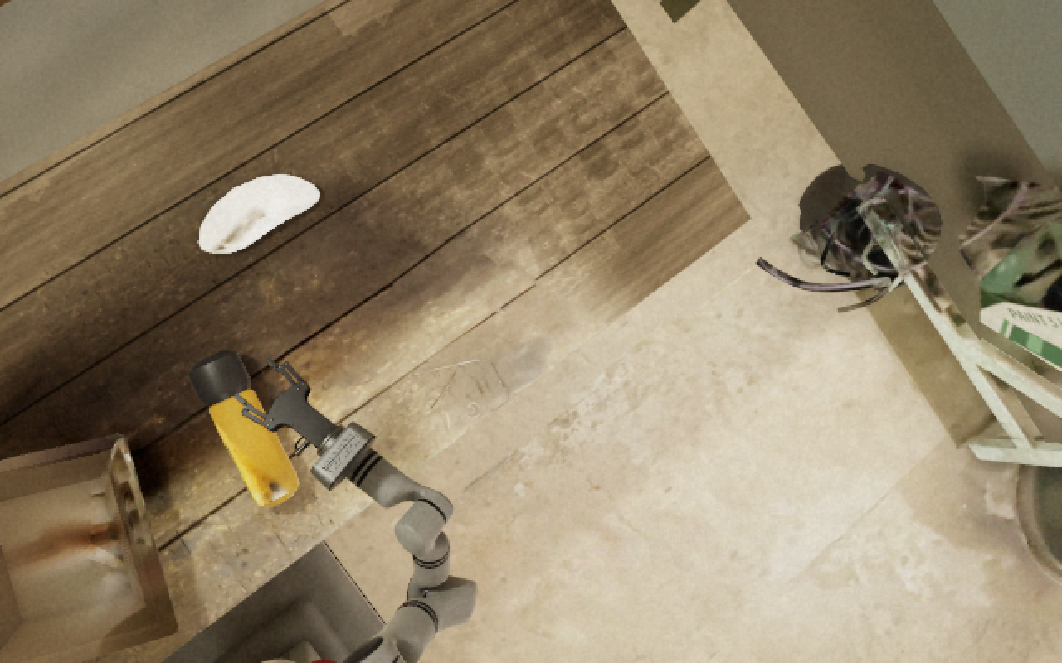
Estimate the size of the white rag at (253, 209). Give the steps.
Real size ≈ 21.0 cm
Endpoints: (199, 243), (302, 179)
Apparent size = √((302 - 199)² + (243 - 179)²) = 121 px
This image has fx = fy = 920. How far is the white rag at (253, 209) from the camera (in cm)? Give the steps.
Depth = focal length × real size / apparent size = 920 × 21.0 / 121 = 159.7 cm
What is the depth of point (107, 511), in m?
1.540
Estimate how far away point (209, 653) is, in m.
2.105
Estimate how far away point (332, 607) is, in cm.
218.9
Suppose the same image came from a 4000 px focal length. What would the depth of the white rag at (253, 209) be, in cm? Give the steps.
Depth = focal length × real size / apparent size = 4000 × 21.0 / 121 = 694.2 cm
